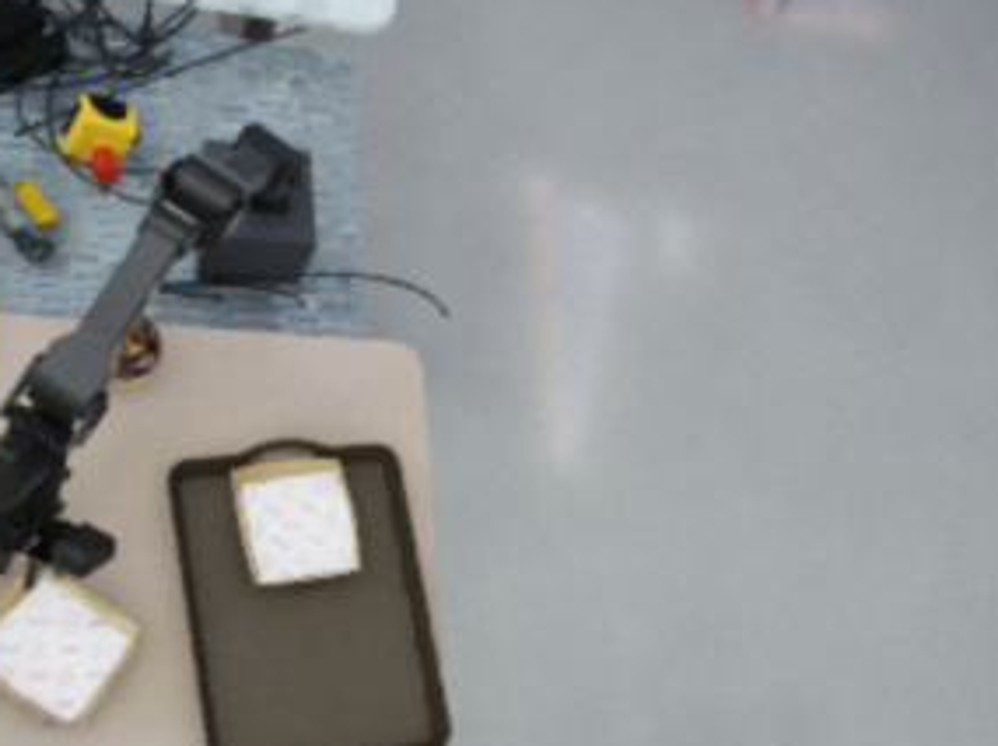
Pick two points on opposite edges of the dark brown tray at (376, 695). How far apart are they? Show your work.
Actual span ≈ 28.7 cm
Opposite edges: (189, 629), (426, 593)
Span in the image = sqrt((426 - 189)^2 + (629 - 593)^2) = 240 px
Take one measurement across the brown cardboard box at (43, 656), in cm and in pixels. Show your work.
Actual span ≈ 13.8 cm
Opposite edges: (15, 699), (87, 591)
Span in the image = sqrt((87 - 15)^2 + (699 - 591)^2) = 130 px
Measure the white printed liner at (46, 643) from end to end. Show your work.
Actual span ≈ 12.9 cm
Opposite edges: (7, 613), (100, 686)
Span in the image = sqrt((100 - 7)^2 + (686 - 613)^2) = 118 px
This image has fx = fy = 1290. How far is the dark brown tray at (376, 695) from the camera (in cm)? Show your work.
Distance = focal length * actual span / span in the image = 1290 * 28.7 / 240 = 154.3 cm
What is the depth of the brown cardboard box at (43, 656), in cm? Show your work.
Distance = focal length * actual span / span in the image = 1290 * 13.8 / 130 = 136.9 cm
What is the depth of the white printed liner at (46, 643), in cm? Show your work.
Distance = focal length * actual span / span in the image = 1290 * 12.9 / 118 = 141.0 cm
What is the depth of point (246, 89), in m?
1.86
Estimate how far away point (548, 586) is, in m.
2.67
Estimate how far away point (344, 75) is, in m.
1.93
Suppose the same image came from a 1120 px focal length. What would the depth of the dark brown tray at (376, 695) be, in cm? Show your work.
Distance = focal length * actual span / span in the image = 1120 * 28.7 / 240 = 133.9 cm
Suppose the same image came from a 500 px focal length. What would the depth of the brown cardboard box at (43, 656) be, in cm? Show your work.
Distance = focal length * actual span / span in the image = 500 * 13.8 / 130 = 53.1 cm
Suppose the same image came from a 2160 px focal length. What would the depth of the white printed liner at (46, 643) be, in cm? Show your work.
Distance = focal length * actual span / span in the image = 2160 * 12.9 / 118 = 236.1 cm
